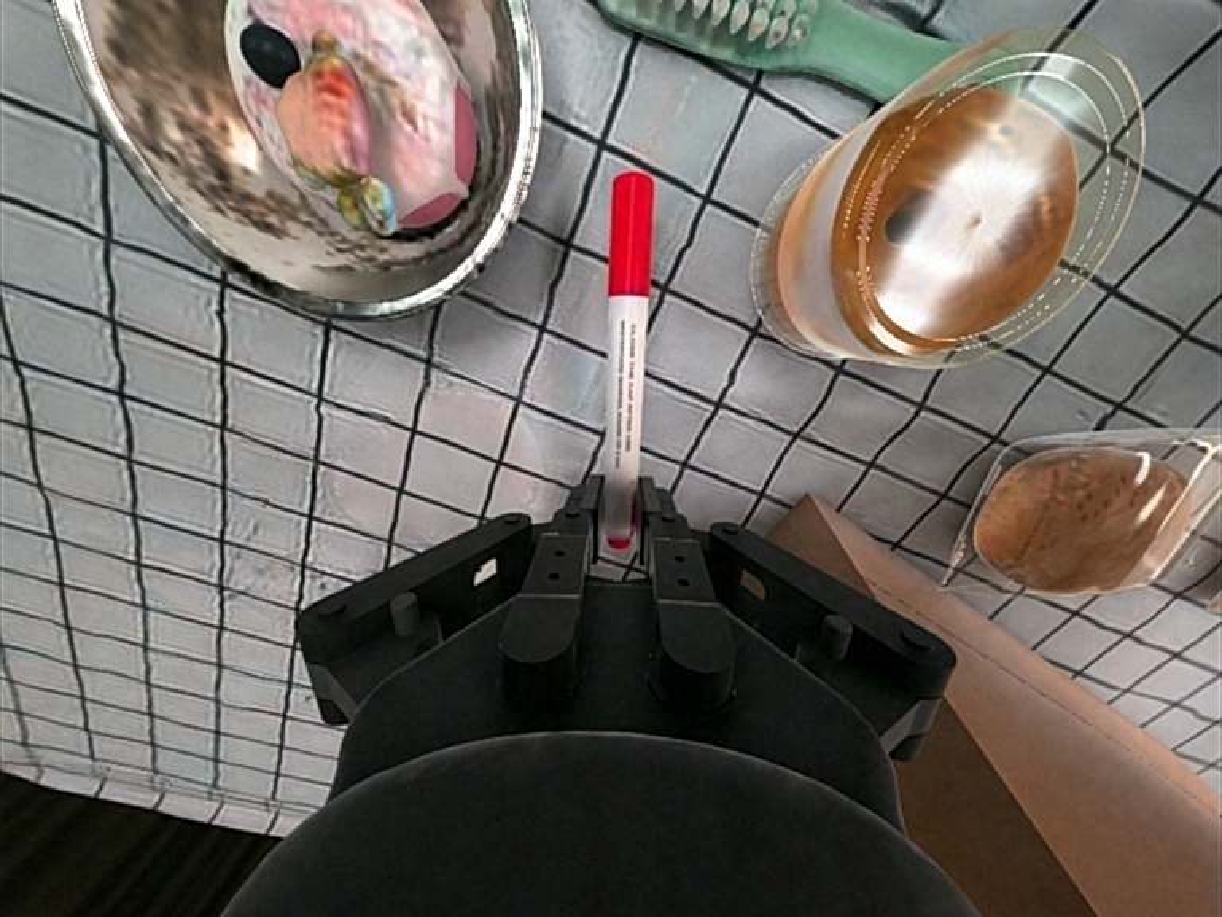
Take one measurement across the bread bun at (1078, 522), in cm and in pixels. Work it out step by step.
Actual size ≈ 7.9 cm
Edge pixels: (1078, 433), (1078, 597)
Size in pixels = 597 - 433 = 164 px
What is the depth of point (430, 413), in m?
0.187
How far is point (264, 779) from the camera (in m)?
0.302
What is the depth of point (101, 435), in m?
0.193
